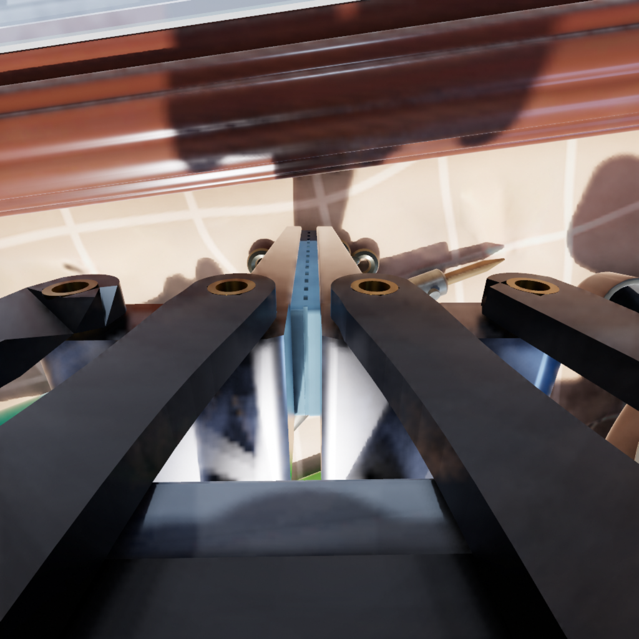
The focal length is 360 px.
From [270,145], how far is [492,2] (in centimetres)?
5.2

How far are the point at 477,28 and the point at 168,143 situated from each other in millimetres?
65

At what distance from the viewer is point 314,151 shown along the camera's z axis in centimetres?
7.8

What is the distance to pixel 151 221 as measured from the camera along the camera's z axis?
0.391ft

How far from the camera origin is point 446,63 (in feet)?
0.231

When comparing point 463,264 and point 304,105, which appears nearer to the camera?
point 304,105

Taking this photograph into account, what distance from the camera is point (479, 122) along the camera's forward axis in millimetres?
76

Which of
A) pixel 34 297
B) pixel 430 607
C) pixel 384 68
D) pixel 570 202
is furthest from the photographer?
pixel 570 202

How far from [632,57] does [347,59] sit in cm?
5.6

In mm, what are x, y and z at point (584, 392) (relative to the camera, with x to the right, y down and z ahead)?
(113, 31, 154)

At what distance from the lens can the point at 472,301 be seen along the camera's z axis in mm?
136

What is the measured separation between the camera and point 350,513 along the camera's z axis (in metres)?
0.023

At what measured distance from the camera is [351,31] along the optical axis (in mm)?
73

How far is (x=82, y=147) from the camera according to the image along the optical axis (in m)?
0.075

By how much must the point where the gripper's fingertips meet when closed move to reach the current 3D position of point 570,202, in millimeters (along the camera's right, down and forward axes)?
(87, -22, 8)

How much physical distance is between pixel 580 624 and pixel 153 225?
0.131 meters

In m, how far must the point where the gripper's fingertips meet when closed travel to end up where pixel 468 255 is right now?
0.059

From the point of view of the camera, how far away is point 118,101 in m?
0.072

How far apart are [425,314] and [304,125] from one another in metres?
0.056

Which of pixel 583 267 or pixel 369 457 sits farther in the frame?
pixel 583 267

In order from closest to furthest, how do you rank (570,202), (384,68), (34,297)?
(34,297)
(384,68)
(570,202)

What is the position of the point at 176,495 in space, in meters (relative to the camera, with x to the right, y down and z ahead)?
(-0.009, 0.012, 0.024)

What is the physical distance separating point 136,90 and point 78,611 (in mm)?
85

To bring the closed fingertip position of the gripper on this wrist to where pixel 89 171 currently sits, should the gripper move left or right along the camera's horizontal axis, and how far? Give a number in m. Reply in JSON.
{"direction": "left", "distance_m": 0.046}

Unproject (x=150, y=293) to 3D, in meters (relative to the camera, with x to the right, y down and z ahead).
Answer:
(-0.061, -0.009, 0.130)

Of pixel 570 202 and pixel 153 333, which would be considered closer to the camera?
pixel 153 333

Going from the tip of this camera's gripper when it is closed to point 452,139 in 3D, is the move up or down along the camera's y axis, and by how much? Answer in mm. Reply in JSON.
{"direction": "up", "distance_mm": 23}
